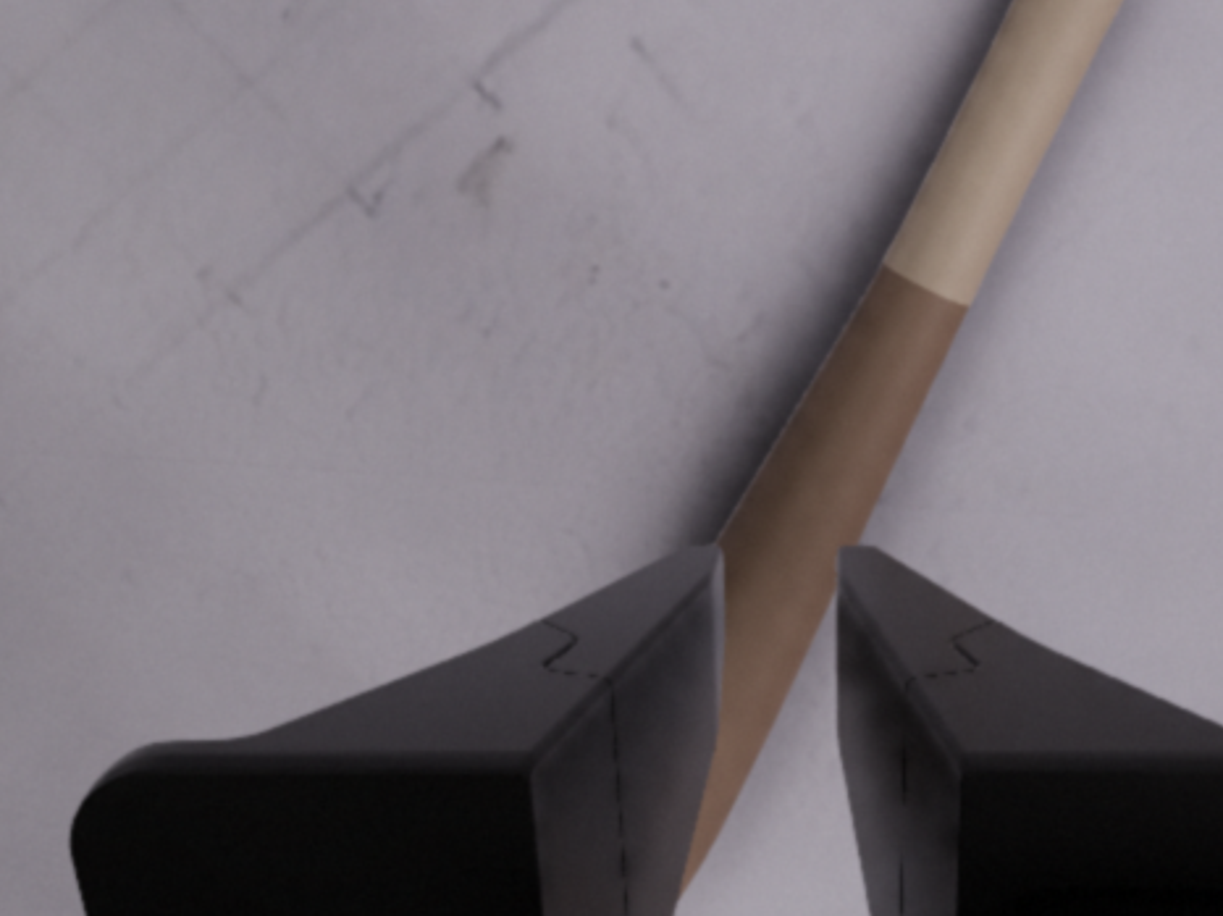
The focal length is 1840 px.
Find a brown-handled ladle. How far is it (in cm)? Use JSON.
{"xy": [948, 261], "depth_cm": 26.3}
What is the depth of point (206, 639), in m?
0.286
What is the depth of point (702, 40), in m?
0.265
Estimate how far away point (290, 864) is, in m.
0.114
